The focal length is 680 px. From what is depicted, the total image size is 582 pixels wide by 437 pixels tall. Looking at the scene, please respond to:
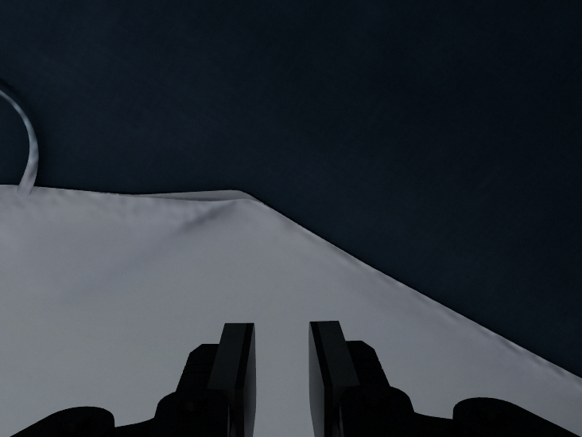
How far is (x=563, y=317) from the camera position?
11.67 inches

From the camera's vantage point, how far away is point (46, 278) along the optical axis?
0.893 ft

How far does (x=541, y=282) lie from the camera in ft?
0.94

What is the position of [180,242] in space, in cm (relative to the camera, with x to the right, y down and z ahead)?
(-4.3, 0.9, 26.8)

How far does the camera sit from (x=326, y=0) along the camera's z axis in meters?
0.23

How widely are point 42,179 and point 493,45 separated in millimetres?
171

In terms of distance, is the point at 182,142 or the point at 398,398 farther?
the point at 182,142

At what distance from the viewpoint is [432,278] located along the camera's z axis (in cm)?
28.4

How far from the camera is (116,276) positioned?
275 millimetres

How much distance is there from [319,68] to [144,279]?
0.11 metres

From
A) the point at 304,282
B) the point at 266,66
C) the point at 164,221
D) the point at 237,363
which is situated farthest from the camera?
the point at 304,282

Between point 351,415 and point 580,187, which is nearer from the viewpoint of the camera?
point 351,415

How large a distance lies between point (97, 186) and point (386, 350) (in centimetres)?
14.2

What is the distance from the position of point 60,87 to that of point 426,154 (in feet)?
0.44

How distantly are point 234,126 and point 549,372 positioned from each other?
184 millimetres

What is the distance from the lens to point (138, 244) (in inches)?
10.42

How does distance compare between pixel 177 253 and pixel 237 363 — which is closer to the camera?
pixel 237 363

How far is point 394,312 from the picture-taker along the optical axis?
290 millimetres

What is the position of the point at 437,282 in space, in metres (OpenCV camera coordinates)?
(0.062, 0.027, 0.285)

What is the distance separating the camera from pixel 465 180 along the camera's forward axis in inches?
10.30

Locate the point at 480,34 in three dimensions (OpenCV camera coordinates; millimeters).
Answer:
(65, -63, 234)

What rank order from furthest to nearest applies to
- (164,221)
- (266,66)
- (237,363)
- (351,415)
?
(164,221), (266,66), (237,363), (351,415)

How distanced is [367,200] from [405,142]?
28mm
